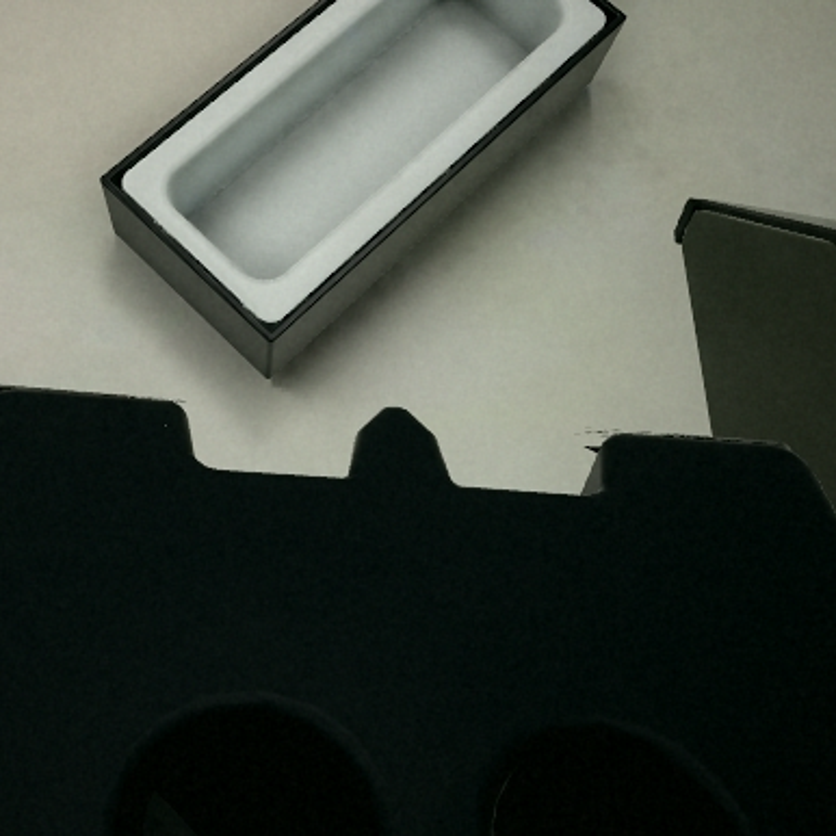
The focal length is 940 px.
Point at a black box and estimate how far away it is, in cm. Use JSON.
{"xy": [419, 98], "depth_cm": 20.6}
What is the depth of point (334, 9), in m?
0.19
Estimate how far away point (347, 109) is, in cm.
20.4
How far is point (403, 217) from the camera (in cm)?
17.7
